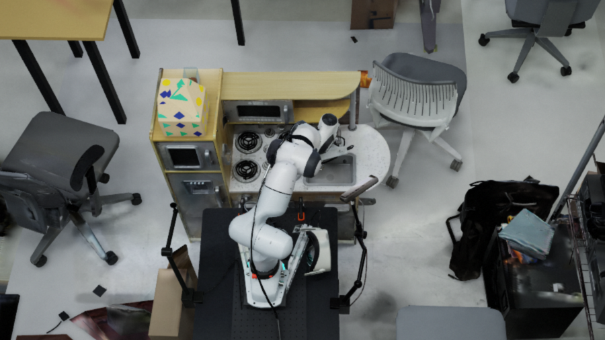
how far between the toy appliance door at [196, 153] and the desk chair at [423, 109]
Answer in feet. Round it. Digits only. 4
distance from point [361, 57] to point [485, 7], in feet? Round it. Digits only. 3
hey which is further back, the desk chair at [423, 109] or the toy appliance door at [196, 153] desk chair
